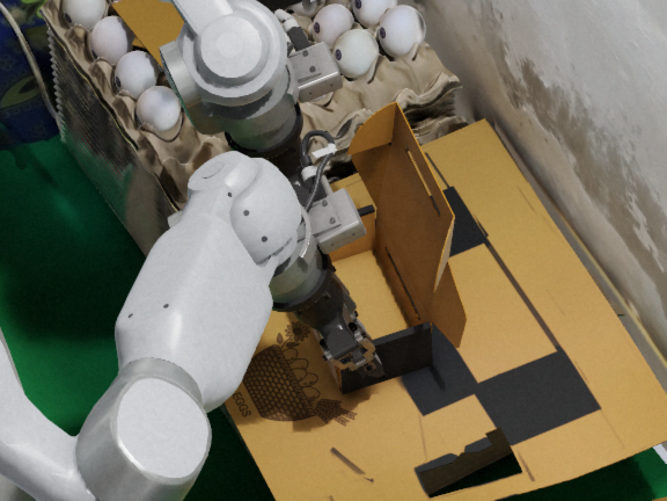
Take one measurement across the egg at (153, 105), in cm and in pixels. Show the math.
Actual size ≈ 4.2 cm
Edge pixels: (138, 100), (179, 115)
Size in the image = √((179 - 138)² + (115 - 100)²) = 44 px
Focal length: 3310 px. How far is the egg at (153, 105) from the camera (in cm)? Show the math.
Depth = focal length · actual size / size in the image = 3310 · 4.2 / 44 = 316.0 cm
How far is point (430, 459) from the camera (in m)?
2.979
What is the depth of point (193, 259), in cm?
262.7
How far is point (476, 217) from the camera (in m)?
3.137
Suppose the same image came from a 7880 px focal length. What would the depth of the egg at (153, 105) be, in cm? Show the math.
Depth = focal length · actual size / size in the image = 7880 · 4.2 / 44 = 752.2 cm
